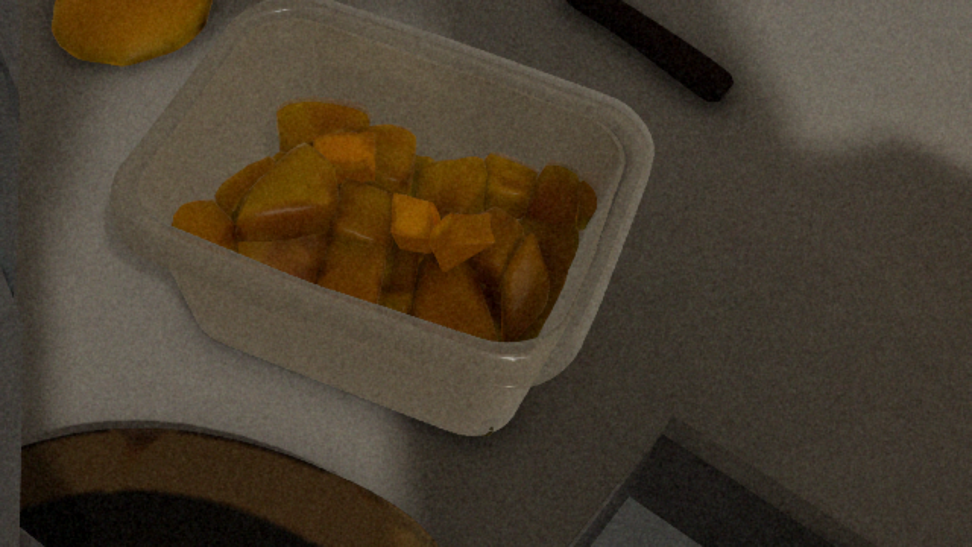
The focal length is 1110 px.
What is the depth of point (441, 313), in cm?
39.8
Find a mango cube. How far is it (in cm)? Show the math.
Position in the image: (465, 228)
Opposite edges: (433, 251), (490, 218)
Apparent size = √((490 - 433)² + (251 - 218)²) = 66 px
True size ≈ 2.4 cm
Depth = focal length · true size / apparent size = 1110 · 2.4 / 66 = 40.4 cm
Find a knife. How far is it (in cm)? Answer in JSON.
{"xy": [688, 69], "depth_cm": 54.3}
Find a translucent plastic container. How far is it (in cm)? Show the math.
Position in the image: (542, 120)
Opposite edges: (156, 119), (604, 292)
Apparent size = √((604 - 156)² + (292 - 119)²) = 480 px
True size ≈ 16.9 cm
Depth = focal length · true size / apparent size = 1110 · 16.9 / 480 = 39.1 cm
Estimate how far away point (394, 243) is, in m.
0.427
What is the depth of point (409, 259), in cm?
41.8
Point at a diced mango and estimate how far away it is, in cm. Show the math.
Position in the image: (565, 184)
Opposite edges: (528, 199), (576, 207)
Apparent size = √((576 - 528)² + (207 - 199)²) = 49 px
True size ≈ 1.9 cm
Depth = focal length · true size / apparent size = 1110 · 1.9 / 49 = 43.0 cm
